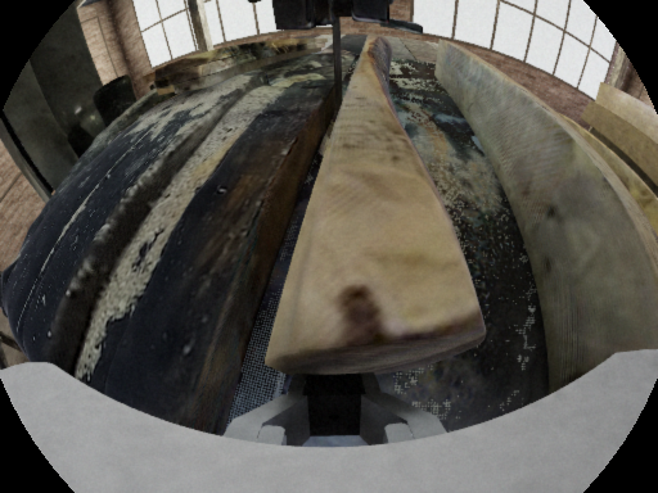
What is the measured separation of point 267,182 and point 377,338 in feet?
0.522

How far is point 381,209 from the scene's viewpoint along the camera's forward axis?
8.2 cm

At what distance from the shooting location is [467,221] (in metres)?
0.216

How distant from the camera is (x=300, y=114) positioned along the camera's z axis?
258 millimetres

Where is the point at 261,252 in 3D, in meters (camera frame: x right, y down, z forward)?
(-0.048, 0.004, 0.169)

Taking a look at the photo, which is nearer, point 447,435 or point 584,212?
point 447,435

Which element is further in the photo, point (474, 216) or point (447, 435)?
point (474, 216)

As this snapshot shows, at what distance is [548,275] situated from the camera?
0.152 metres

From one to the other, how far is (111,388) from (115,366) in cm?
1.6

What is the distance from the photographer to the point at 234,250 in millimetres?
151

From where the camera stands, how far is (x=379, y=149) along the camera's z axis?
104 mm

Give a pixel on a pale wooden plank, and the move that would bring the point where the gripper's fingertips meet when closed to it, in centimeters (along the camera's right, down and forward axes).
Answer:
(395, 268), offset (1.7, -4.7, -1.4)

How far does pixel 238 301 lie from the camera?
14.0 cm

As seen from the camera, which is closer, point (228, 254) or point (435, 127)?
point (228, 254)

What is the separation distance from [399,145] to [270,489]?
0.409 ft

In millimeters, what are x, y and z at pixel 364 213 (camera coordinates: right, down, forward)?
(12, -11, 81)

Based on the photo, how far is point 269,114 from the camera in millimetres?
270

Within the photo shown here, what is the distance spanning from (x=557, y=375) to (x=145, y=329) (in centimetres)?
30.2
